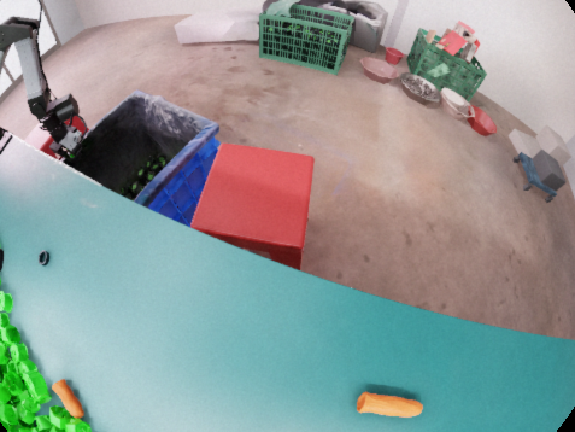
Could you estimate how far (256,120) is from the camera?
1333 mm

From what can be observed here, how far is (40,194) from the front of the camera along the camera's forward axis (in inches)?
11.10

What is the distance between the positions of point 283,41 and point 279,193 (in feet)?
5.088

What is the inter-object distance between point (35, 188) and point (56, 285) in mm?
225

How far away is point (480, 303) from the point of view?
37.11 inches

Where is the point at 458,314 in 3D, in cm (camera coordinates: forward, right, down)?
(91.9, 83.9, 48.5)

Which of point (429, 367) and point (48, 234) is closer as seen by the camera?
point (429, 367)

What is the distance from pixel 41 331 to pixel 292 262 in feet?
1.860

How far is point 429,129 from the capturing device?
1452 millimetres

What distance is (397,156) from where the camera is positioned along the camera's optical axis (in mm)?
1299

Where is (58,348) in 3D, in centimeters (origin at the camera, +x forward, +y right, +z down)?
(18.9, -31.0, 18.4)

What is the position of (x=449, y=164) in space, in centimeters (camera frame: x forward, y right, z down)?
(132.3, 105.8, -32.7)

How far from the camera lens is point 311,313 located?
0.830 ft

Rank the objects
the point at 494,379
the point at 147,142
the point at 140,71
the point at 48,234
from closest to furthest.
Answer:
the point at 494,379 < the point at 48,234 < the point at 147,142 < the point at 140,71

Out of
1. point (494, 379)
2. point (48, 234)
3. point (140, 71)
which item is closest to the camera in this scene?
point (494, 379)

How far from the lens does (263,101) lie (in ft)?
4.631

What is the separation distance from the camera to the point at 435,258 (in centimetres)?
103.9

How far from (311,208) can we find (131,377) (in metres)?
0.981

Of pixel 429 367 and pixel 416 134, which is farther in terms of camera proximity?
pixel 416 134

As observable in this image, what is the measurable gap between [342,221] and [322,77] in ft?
3.799

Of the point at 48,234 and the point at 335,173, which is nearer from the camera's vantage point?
the point at 48,234

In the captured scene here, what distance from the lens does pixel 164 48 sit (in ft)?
5.767

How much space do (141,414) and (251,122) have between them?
1.380 metres
